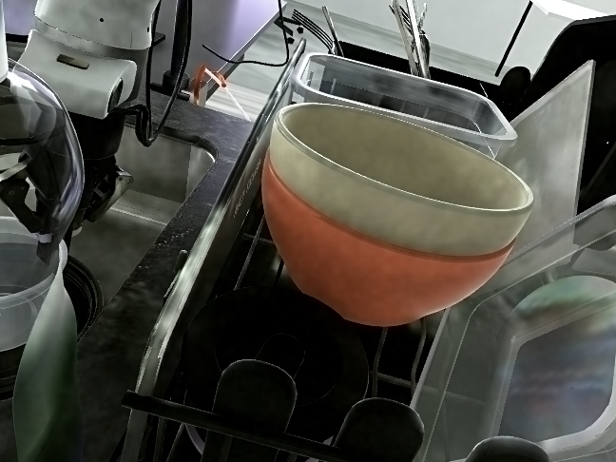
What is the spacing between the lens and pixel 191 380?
227 millimetres

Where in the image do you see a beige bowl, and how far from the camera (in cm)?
(456, 188), 35.2 cm

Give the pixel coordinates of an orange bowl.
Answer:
(439,281)

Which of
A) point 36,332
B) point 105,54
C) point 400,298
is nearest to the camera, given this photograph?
point 36,332

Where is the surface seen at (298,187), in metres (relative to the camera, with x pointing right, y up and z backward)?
(-0.005, 0.021, -0.257)

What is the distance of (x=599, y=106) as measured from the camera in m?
0.44

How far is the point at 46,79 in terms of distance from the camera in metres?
0.36

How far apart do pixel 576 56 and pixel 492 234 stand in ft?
1.04

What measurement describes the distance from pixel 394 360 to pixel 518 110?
0.27 meters

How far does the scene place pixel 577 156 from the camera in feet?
1.14

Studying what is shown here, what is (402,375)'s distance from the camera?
38.4cm

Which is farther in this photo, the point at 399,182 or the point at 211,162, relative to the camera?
the point at 211,162

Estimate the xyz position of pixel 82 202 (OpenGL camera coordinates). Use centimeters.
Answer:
(-21.0, 2.7, -49.6)

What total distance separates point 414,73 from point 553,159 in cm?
17.9

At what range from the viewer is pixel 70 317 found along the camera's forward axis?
0.20 metres

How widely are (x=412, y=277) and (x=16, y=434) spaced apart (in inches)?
6.57

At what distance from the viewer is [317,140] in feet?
1.15

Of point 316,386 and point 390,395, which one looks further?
point 390,395

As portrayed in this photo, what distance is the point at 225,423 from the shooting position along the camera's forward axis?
0.595ft
